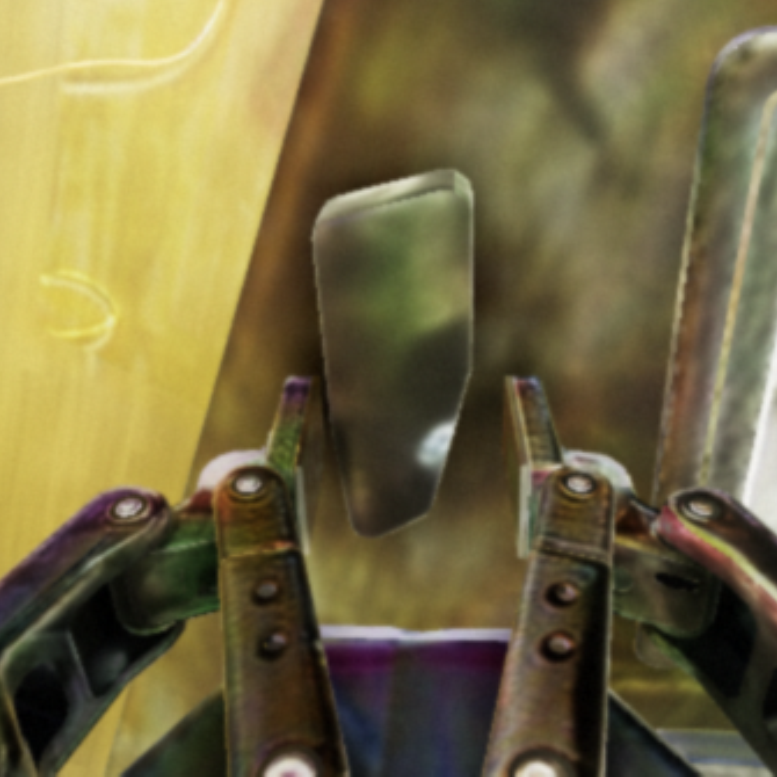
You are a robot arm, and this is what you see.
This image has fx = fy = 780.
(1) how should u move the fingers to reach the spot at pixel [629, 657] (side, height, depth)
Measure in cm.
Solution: right 6.2, then down 8.8, then forward 0.7
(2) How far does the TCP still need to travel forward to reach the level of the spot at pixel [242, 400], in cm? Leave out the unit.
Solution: 0.7
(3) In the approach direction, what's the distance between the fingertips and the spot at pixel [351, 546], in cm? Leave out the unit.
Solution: 0.9
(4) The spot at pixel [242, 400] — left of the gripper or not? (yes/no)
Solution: yes
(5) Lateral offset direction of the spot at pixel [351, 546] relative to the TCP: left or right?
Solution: left
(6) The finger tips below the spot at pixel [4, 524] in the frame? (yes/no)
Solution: no
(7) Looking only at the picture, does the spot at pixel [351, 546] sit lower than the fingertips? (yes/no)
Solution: yes
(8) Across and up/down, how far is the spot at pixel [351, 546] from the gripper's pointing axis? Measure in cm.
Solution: left 1.7, then down 4.8
